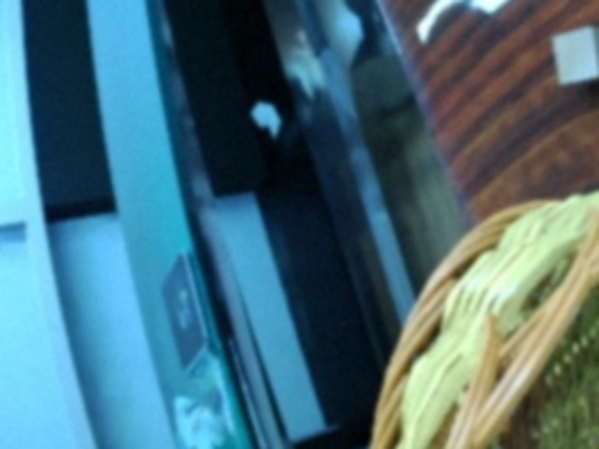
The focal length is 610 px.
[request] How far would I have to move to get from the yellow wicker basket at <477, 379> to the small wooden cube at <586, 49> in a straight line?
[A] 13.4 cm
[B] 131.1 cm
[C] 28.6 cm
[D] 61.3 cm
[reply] [C]
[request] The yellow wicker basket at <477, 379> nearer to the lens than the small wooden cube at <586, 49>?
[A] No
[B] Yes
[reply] [B]
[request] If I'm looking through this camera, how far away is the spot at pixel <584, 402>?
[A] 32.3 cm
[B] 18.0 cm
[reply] [B]
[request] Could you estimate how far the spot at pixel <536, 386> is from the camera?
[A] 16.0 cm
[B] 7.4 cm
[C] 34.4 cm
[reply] [A]
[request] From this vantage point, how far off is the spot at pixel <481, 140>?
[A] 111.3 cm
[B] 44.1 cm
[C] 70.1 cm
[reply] [B]
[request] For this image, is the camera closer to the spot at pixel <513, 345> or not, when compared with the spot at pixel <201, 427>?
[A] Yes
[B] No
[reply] [A]
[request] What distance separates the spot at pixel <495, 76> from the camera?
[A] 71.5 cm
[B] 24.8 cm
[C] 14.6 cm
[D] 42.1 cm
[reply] [D]
